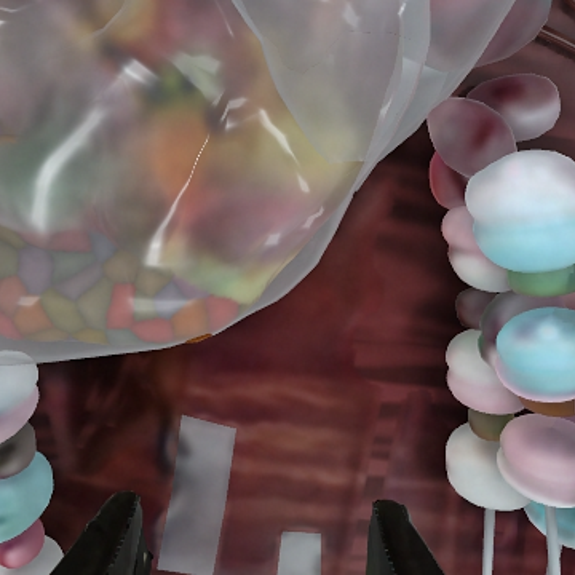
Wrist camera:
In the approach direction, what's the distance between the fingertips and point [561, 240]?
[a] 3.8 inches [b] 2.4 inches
[b] 2.4 inches
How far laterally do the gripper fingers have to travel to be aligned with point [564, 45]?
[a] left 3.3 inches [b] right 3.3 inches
[b] right 3.3 inches
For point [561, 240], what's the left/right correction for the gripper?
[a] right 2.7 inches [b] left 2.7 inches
[a] right 2.7 inches
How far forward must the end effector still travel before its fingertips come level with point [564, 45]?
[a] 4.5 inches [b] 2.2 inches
[a] 4.5 inches
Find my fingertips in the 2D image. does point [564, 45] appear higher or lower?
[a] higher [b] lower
[a] higher
